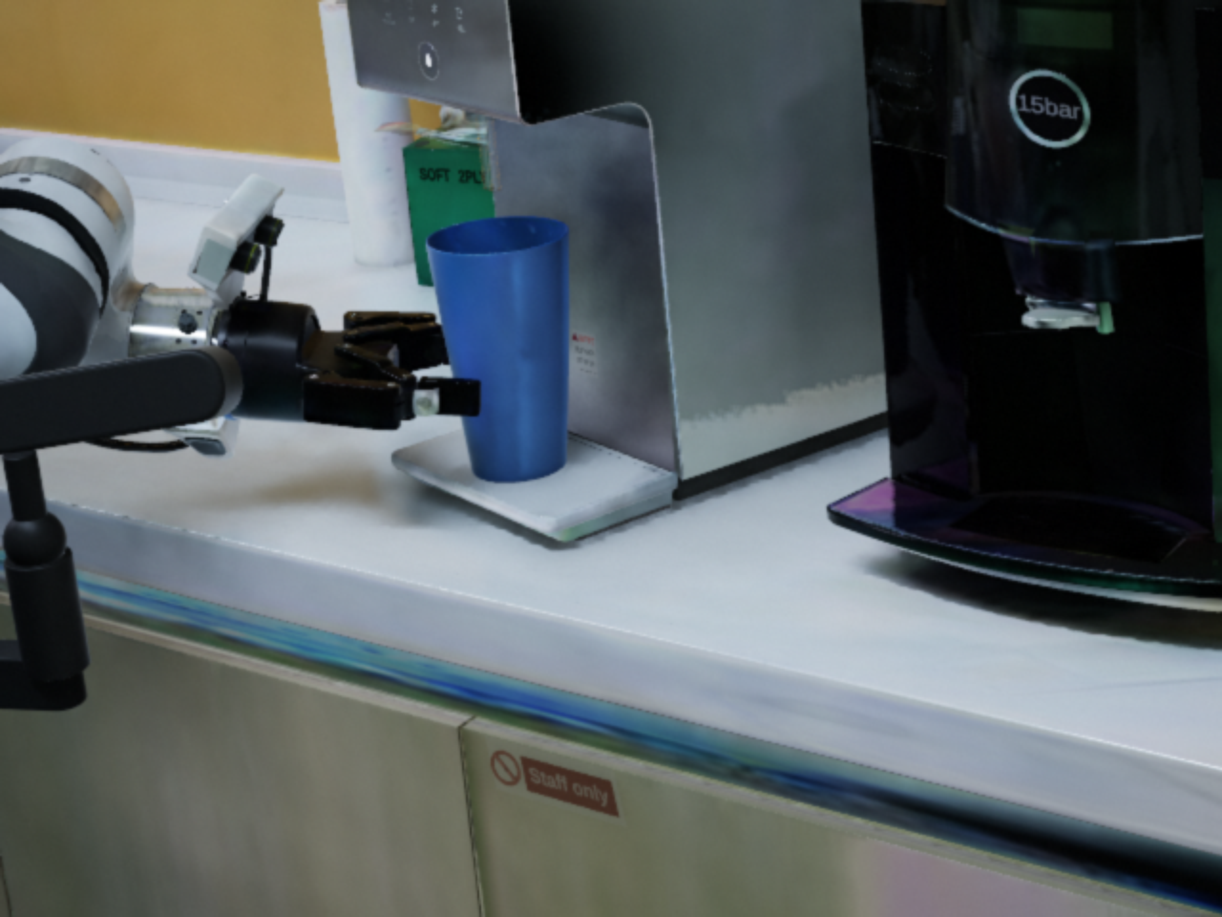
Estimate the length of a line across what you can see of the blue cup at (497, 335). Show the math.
Actual size ≈ 16.4 cm
Endpoints: (497, 218), (497, 483)
Size in the image = 483 - 218 = 265 px
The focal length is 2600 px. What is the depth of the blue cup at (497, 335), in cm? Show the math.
Depth = focal length · actual size / size in the image = 2600 · 16.4 / 265 = 160.9 cm
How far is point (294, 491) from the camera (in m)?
1.67
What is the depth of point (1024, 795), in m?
1.28
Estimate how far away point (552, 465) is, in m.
1.59
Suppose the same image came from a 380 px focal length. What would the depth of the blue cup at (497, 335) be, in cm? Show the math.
Depth = focal length · actual size / size in the image = 380 · 16.4 / 265 = 23.5 cm
